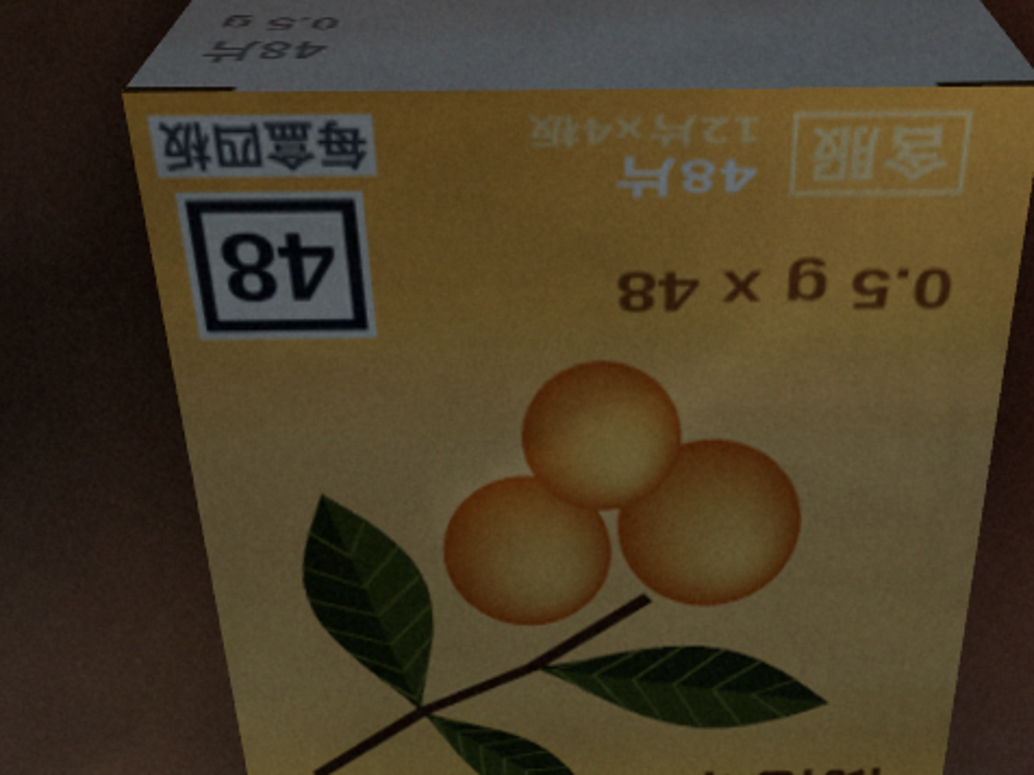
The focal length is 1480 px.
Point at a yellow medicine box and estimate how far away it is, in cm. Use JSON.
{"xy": [637, 216], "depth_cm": 8.5}
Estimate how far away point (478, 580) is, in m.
0.098
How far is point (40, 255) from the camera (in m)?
0.121
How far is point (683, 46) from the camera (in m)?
0.087
